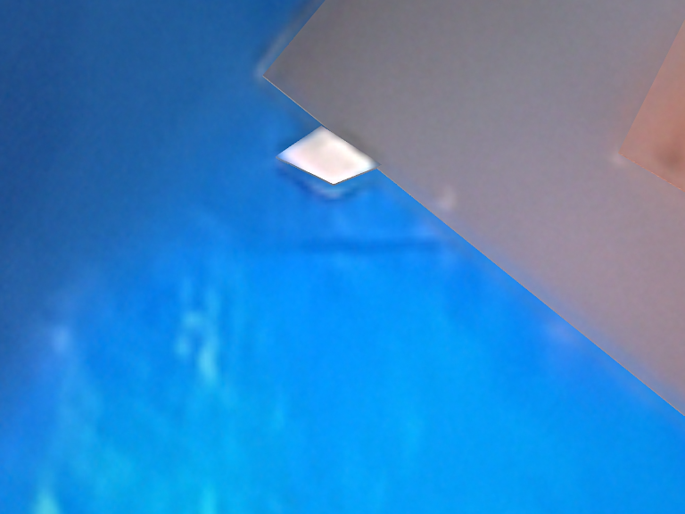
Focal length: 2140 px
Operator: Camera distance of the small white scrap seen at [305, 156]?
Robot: about 1015 mm
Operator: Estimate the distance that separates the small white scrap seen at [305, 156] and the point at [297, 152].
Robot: about 4 mm
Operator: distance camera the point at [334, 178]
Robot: about 1012 mm
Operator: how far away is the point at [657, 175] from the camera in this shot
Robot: about 1014 mm
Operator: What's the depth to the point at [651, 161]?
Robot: about 1016 mm
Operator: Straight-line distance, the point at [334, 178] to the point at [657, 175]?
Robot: about 153 mm
